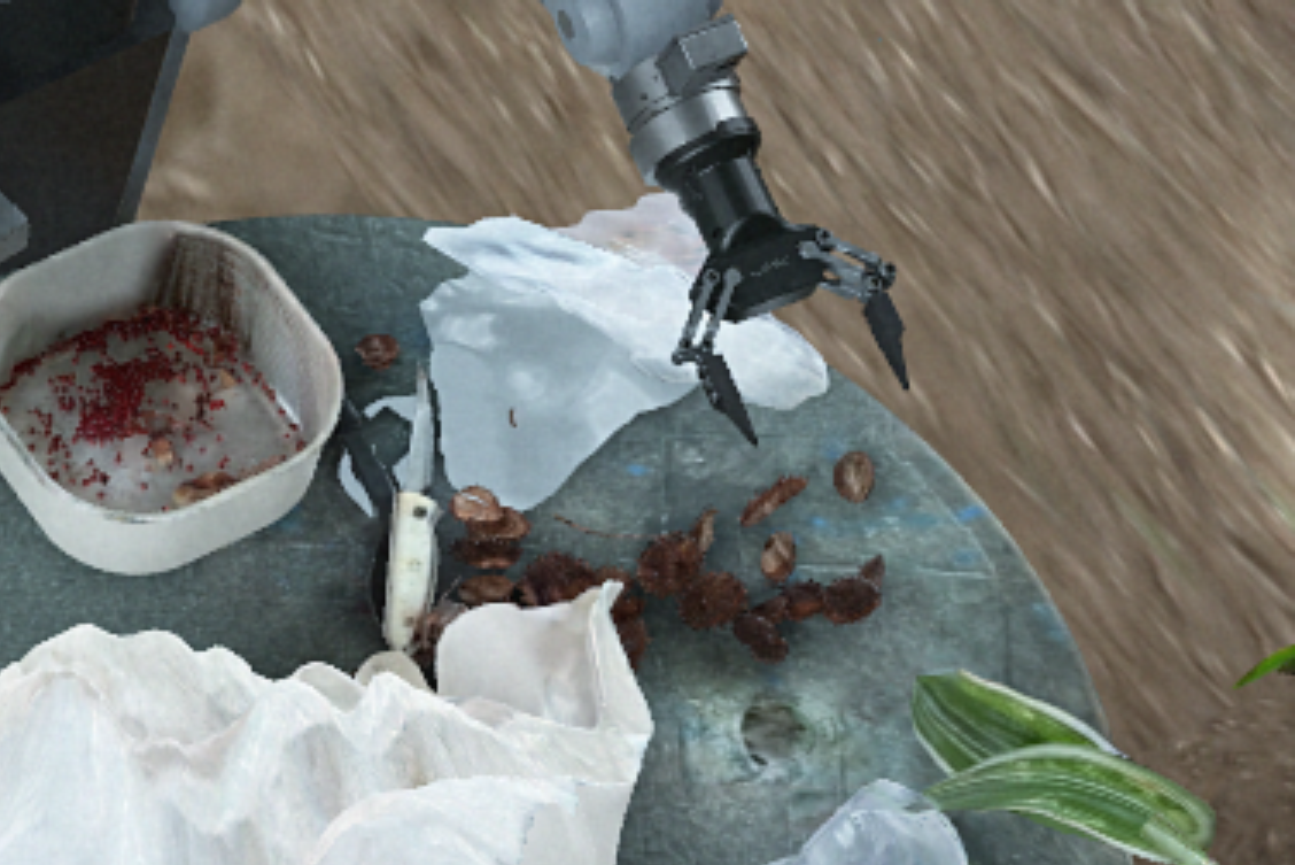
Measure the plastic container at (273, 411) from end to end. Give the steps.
Physical size ≈ 21.6 cm
Edges: (0, 470), (309, 315)
Size in the image = √((309 - 0)² + (470 - 315)²) = 346 px
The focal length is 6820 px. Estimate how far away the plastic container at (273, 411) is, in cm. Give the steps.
Depth = focal length × physical size / size in the image = 6820 × 21.6 / 346 = 425.8 cm
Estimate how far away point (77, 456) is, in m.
4.283
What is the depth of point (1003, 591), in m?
4.257
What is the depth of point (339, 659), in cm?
421.1
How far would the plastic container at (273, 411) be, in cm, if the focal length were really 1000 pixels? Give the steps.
Depth = focal length × physical size / size in the image = 1000 × 21.6 / 346 = 62.4 cm
